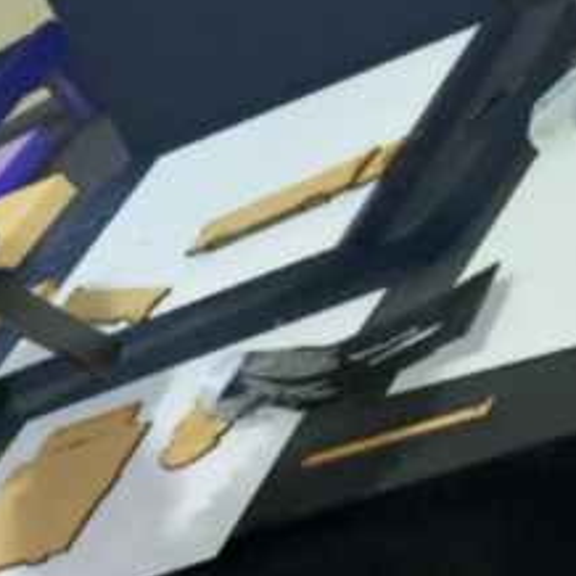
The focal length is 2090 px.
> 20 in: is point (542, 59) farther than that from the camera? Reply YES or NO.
YES.
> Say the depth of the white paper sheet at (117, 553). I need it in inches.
36.4
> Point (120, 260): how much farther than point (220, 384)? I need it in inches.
9.0
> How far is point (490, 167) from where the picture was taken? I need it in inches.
37.3
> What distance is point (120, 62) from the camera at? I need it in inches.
50.6
